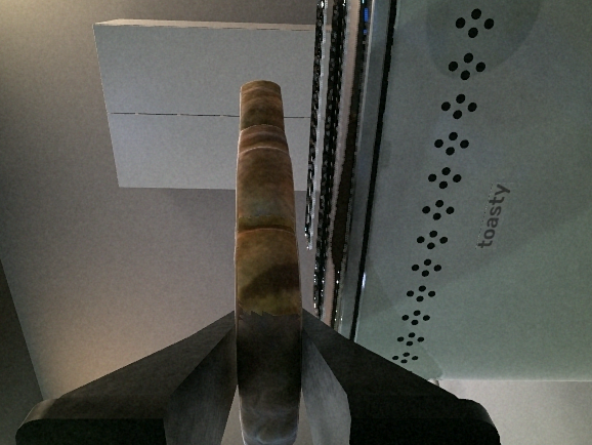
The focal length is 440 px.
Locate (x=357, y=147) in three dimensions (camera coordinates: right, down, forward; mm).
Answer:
(26, -32, 185)

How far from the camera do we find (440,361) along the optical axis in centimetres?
24.2

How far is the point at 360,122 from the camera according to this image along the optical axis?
182mm

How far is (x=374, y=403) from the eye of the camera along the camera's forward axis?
0.277 ft

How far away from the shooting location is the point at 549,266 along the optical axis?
0.212 meters

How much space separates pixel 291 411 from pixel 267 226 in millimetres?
62

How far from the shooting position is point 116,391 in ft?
0.285

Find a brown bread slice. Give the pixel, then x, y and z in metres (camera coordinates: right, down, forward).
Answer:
[267, 299], at (-0.008, 0.023, 0.127)

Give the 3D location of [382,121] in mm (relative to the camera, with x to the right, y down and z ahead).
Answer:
(35, -41, 180)

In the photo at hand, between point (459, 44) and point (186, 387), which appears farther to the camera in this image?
point (459, 44)

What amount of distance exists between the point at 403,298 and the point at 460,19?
125 mm

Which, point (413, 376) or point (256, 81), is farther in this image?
point (256, 81)

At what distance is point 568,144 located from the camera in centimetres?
18.5

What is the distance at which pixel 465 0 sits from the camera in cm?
16.2

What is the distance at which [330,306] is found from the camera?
9.04 inches

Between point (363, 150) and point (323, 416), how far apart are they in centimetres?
11.0

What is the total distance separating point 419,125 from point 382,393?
122mm

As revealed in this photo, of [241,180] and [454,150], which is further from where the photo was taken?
[454,150]
